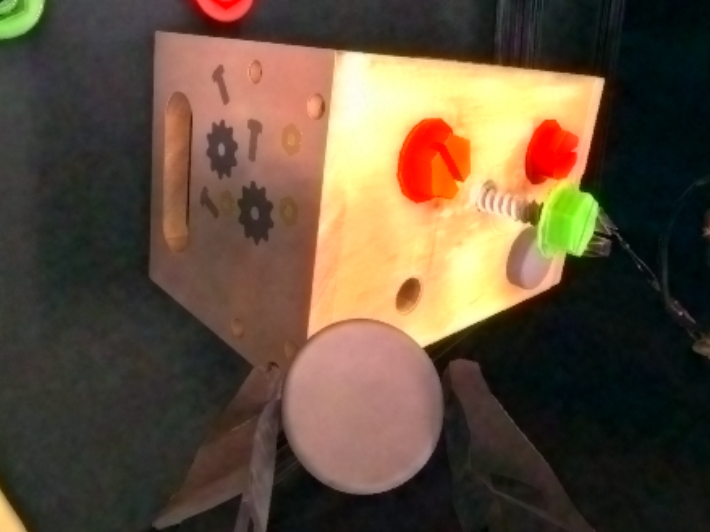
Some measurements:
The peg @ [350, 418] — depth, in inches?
4.3 inches.
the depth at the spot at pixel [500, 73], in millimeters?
223 millimeters.
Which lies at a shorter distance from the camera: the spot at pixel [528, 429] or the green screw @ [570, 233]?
The green screw @ [570, 233].
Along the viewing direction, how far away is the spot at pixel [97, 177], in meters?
0.246 meters.
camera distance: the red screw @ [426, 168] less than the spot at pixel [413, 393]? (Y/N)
N.
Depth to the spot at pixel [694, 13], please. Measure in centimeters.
49.7 centimeters.
